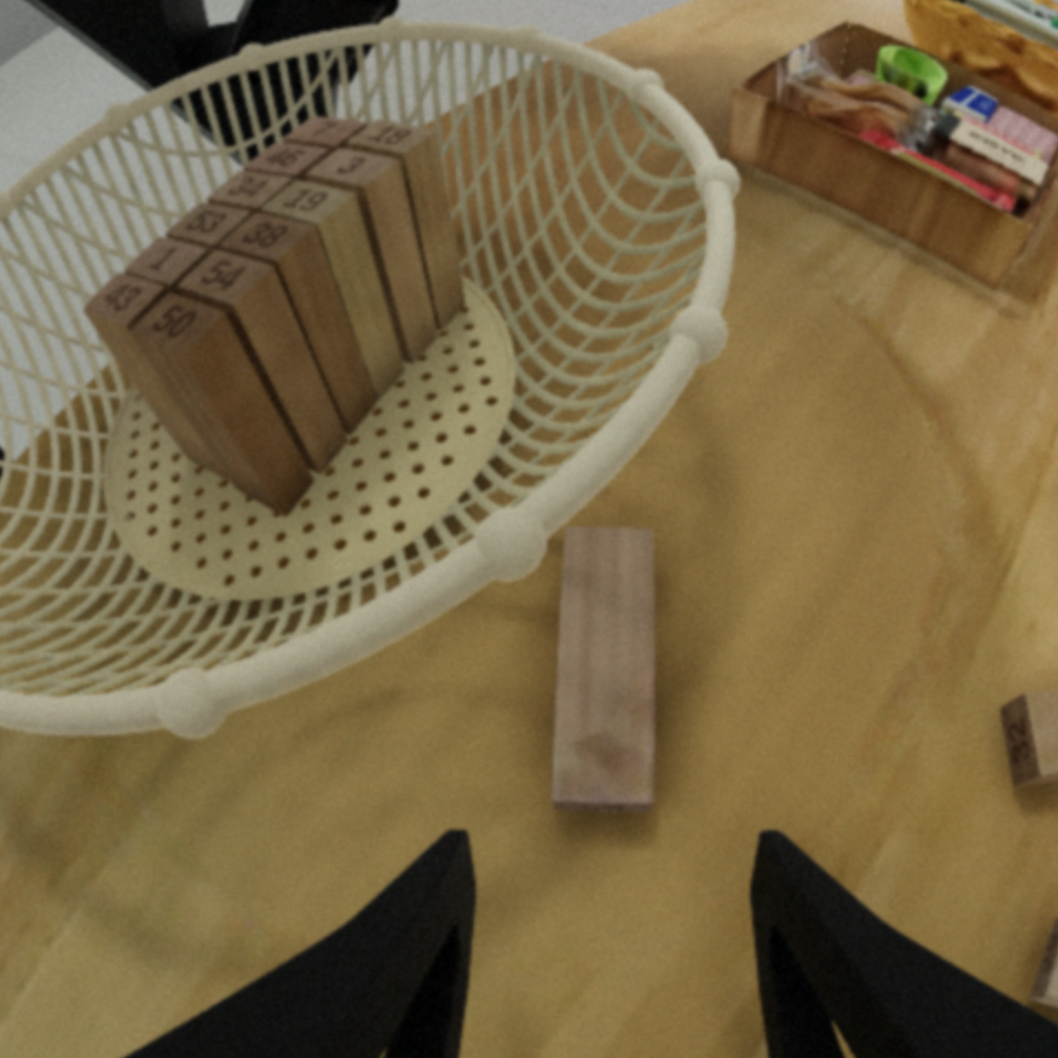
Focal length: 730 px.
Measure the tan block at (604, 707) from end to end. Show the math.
True size ≈ 6.7 cm
Edges: (604, 527), (604, 812)
Apparent size = 812 - 527 = 285 px
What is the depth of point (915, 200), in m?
0.234
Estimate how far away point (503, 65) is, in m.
0.192
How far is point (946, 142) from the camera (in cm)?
24.3
